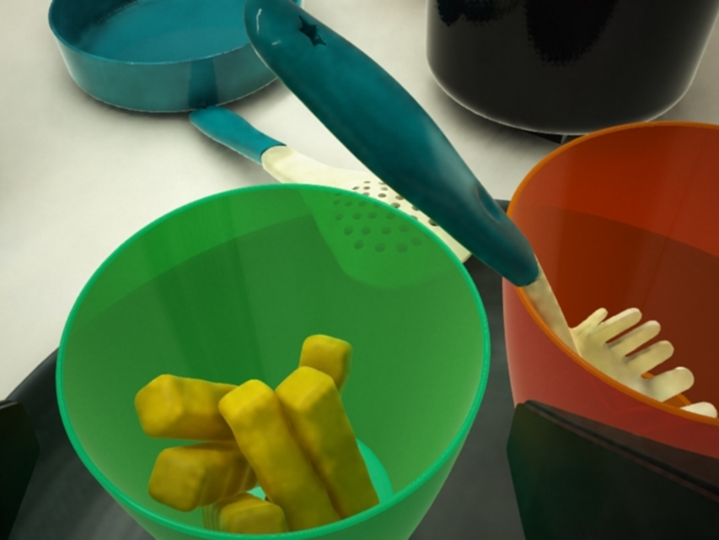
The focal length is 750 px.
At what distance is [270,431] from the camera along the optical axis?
6.19 inches

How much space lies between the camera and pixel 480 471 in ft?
0.664

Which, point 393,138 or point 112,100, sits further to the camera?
point 112,100

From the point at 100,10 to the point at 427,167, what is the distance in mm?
312

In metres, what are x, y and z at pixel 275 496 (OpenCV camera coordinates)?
(-0.018, 0.049, 0.161)

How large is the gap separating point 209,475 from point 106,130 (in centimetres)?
20.7

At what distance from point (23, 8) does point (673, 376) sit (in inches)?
13.96

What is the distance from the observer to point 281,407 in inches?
6.24

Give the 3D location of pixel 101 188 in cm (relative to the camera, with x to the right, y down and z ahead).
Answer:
(-10.1, -3.2, 29.0)

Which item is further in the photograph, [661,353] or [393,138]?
[661,353]

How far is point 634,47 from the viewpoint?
0.843 ft

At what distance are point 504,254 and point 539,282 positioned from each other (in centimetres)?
1.3

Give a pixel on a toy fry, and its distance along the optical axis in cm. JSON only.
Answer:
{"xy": [178, 473], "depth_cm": 14.8}

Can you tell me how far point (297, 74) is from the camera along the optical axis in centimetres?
9.7

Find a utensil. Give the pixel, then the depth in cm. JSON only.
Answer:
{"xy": [363, 86], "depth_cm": 10.6}

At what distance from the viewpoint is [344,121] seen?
102 millimetres

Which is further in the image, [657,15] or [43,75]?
[43,75]

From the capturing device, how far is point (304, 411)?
15.5cm

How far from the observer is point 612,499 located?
0.248 ft
